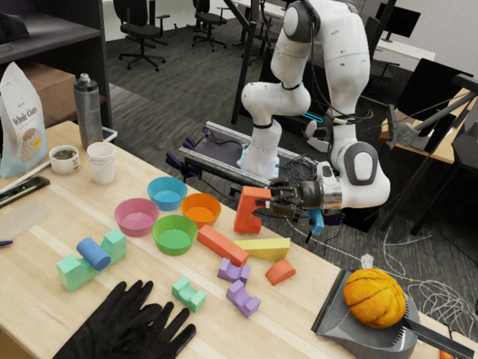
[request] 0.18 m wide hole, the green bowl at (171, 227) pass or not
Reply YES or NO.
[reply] YES.
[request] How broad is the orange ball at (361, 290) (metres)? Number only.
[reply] 0.128
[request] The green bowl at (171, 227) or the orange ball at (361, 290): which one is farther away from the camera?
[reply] green bowl
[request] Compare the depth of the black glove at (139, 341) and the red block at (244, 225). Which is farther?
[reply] red block
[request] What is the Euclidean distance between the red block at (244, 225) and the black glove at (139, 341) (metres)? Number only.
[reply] 0.396
